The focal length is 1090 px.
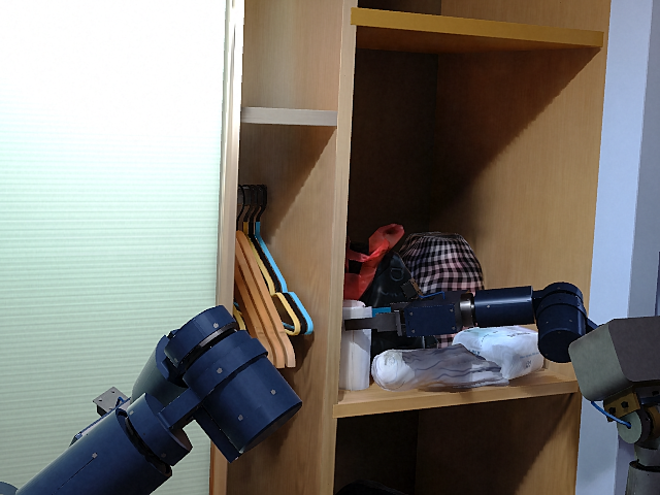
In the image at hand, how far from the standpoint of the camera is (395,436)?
2.206 m

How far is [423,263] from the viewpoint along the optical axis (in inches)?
77.27

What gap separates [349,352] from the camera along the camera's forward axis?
5.444 ft

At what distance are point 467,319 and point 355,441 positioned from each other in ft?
2.072

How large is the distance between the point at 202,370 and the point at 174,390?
0.224ft

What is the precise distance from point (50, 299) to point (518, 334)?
2.740ft

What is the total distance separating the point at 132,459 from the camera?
2.847 ft

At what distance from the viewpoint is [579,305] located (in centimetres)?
155.0

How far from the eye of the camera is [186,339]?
2.895 ft

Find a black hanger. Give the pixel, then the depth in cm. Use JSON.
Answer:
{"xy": [289, 298], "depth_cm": 161.8}

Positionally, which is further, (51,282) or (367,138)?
(367,138)

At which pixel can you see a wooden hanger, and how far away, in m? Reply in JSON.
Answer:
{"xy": [274, 323], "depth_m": 1.596}

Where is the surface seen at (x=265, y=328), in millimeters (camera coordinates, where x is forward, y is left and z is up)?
(1584, 93, -117)

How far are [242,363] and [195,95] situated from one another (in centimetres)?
55.7

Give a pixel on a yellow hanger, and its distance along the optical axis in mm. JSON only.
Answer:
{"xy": [259, 262], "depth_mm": 1681}

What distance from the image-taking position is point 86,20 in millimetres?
1269

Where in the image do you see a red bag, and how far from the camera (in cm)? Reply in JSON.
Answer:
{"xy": [394, 232], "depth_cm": 187.8}

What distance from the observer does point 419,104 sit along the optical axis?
213.1 cm

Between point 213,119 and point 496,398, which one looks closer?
point 213,119

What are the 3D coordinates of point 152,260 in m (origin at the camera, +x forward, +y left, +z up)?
(1.346, 0.219, -0.016)

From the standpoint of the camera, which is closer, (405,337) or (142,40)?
(142,40)

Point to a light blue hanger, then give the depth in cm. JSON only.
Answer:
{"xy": [282, 278], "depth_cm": 166.5}
